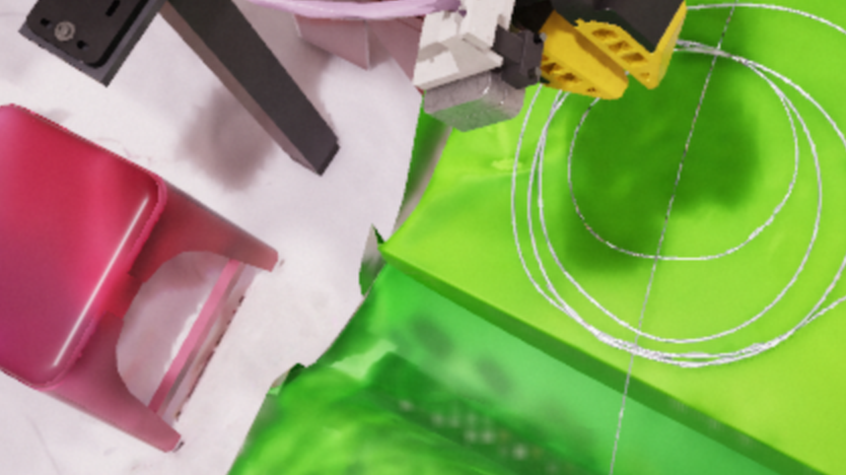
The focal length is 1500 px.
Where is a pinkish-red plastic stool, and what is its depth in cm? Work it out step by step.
Pixel: (55, 248)
Edge pixels: (22, 383), (140, 166)
Apparent size = √((140 − 22)² + (383 − 166)²) = 247 px
Physical size ≈ 21.9 cm
Distance = focal length × physical size ÷ apparent size = 1500 × 21.9 ÷ 247 = 133.0 cm
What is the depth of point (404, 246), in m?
1.033
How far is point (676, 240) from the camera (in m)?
1.002
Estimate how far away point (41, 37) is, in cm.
109.4
